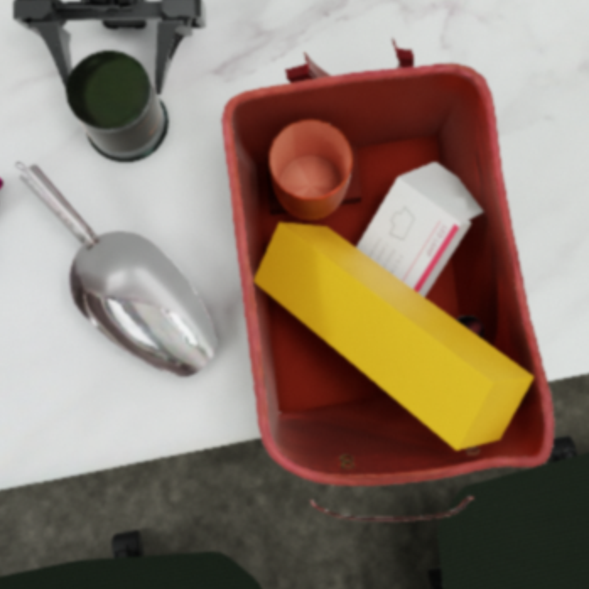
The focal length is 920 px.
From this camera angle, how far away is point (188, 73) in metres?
1.02

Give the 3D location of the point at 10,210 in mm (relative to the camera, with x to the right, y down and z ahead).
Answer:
(-304, -92, 999)

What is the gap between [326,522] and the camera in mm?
1640

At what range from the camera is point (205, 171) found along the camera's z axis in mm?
1002

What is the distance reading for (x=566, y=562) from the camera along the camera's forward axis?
120.4cm

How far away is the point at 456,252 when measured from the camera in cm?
97.2

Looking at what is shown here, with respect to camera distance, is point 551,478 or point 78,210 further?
point 551,478

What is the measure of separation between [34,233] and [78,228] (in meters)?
0.09

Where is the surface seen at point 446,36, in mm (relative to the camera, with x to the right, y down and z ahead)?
(174, -295, 1025)

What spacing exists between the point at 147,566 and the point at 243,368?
401 millimetres

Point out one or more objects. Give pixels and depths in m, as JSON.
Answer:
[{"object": "white box", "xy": [424, 220], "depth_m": 0.892}, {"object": "yellow long box", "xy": [476, 387], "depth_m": 0.750}, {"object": "silver metal scoop", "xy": [149, 313], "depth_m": 0.975}, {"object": "black cylindrical holder", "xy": [134, 129], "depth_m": 0.932}]

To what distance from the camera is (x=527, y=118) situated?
1.01 m

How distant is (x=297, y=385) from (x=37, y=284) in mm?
295

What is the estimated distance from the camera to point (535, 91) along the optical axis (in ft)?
3.32

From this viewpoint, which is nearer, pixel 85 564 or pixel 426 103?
pixel 426 103

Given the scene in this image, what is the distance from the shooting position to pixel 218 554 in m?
1.23

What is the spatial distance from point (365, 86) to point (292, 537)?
3.272 ft

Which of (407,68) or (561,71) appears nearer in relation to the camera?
(407,68)
